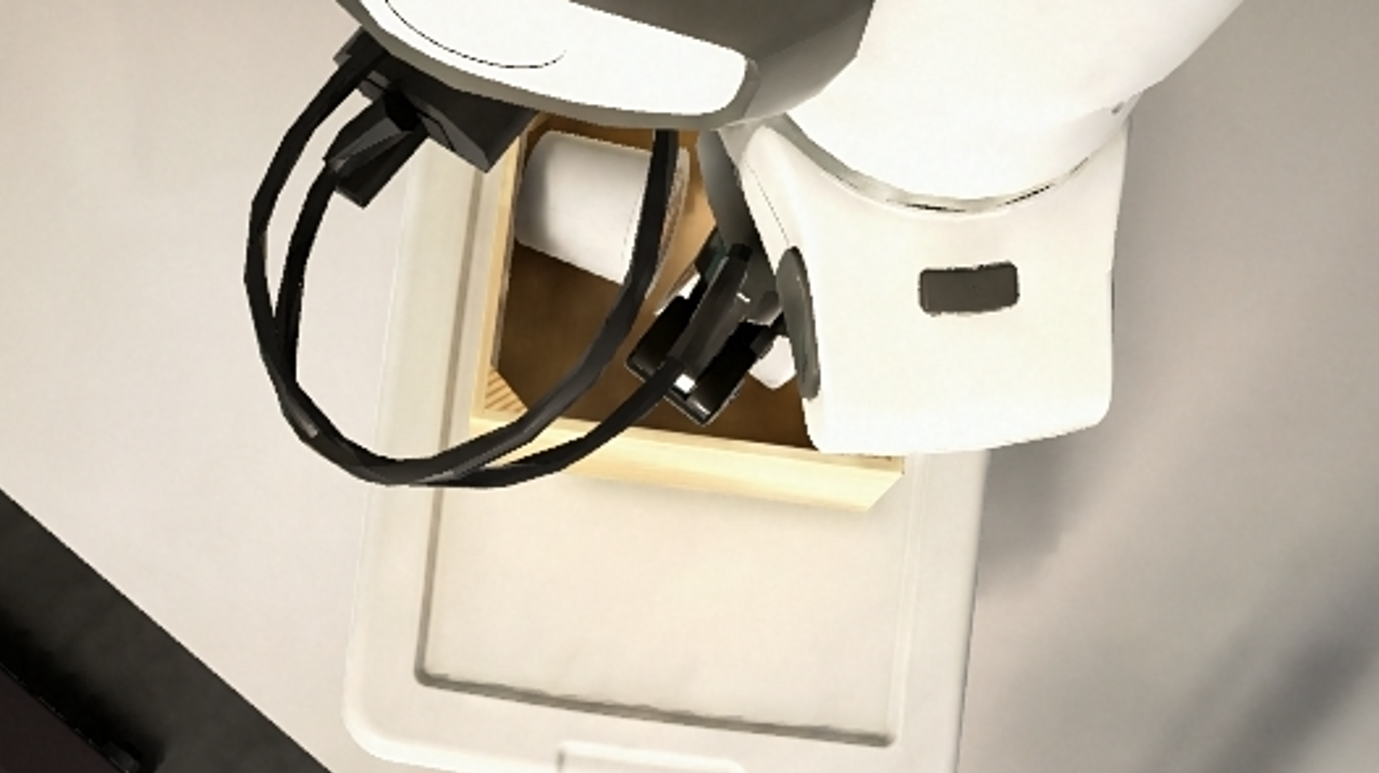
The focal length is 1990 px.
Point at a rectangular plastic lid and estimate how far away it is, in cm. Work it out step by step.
Position in the image: (719, 656)
Edges: (354, 589), (969, 640)
Span in the image = sqrt((969 - 354)**2 + (640 - 589)**2) = 617 px
True span ~ 19.9 cm
Depth = focal length * true span / span in the image = 1990 * 19.9 / 617 = 64.2 cm
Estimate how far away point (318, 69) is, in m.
0.789
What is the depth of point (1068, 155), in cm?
38.6
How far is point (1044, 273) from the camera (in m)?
0.409
